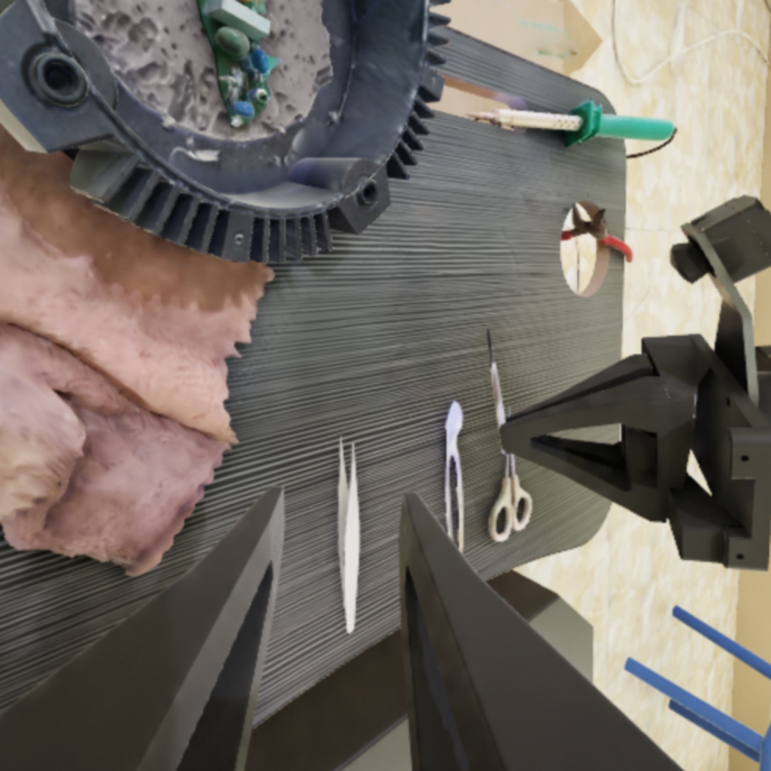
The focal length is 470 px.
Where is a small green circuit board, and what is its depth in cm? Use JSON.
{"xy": [233, 17], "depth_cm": 16.3}
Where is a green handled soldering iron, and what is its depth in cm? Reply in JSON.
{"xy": [584, 114], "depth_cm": 34.9}
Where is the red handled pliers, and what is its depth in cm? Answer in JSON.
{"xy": [595, 231], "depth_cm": 40.0}
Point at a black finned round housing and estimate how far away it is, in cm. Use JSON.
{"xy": [145, 117], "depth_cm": 16.5}
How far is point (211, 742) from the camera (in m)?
0.076
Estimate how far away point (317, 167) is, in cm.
20.0
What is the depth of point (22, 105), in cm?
11.1
